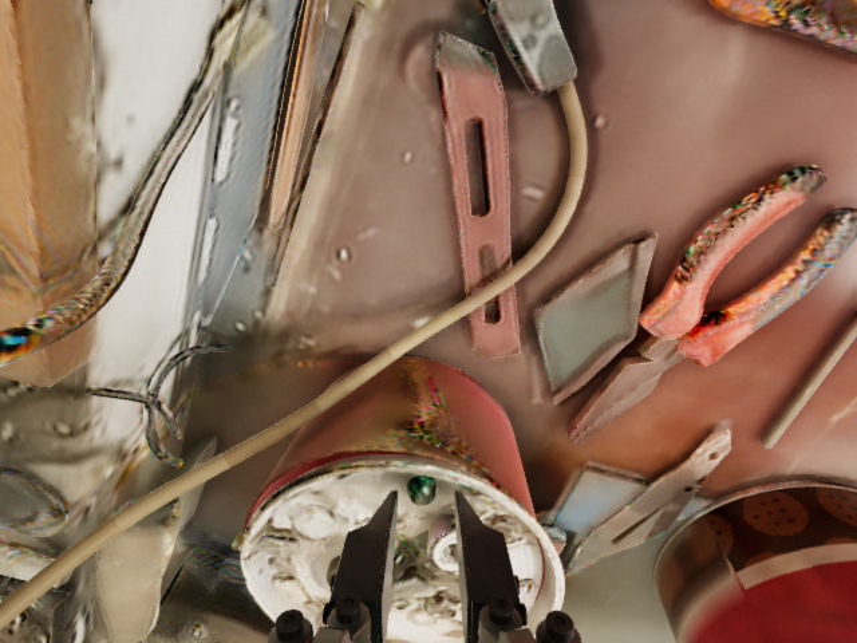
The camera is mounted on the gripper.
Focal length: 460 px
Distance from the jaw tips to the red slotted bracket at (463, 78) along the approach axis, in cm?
4.4

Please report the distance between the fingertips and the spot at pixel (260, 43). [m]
0.179

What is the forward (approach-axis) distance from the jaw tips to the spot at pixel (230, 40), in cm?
1.5

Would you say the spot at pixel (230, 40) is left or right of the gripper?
left

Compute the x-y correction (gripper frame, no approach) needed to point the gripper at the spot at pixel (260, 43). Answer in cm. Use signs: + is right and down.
(-6.0, -16.6)

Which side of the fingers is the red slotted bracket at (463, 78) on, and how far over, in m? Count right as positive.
0.015

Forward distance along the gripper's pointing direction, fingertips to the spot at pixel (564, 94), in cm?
3.9

